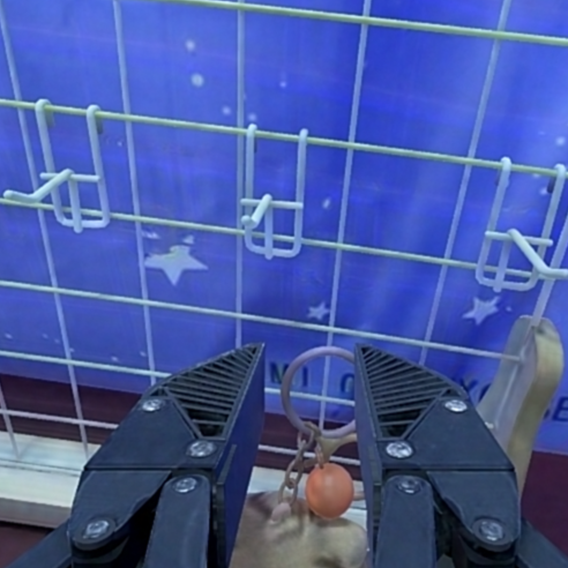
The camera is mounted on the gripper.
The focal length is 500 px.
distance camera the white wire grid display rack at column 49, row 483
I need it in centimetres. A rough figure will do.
35 cm.
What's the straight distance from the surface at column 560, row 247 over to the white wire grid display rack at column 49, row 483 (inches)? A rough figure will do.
13 in.
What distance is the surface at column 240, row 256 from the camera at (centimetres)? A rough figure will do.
25 cm.
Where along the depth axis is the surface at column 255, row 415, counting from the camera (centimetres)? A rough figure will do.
14 cm.
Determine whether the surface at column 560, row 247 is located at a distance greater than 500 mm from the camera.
Nope.
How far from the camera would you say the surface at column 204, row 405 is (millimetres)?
120 mm.
